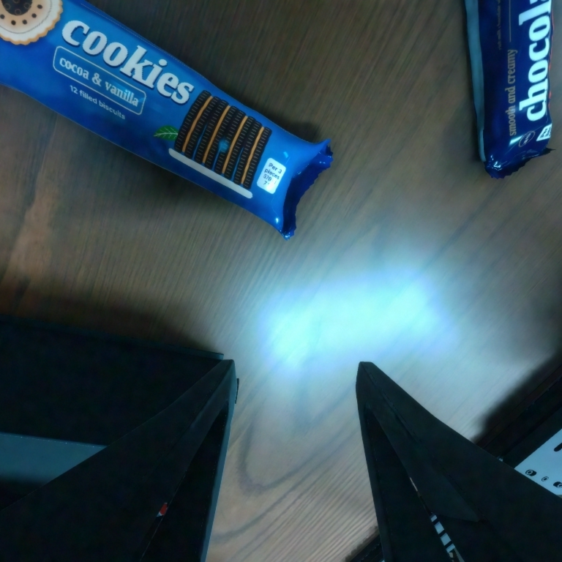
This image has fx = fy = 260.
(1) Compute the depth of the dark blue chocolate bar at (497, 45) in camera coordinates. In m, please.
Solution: That's 0.129 metres.
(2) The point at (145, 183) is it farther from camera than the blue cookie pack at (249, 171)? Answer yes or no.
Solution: yes
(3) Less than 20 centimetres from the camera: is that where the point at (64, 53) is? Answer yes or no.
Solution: yes
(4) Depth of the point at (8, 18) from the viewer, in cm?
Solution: It's roughly 9.9 centimetres from the lens.
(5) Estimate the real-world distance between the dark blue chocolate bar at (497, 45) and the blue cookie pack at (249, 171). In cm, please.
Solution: About 14.0 centimetres apart.
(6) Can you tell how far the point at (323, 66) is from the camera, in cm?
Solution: Roughly 14.1 centimetres.
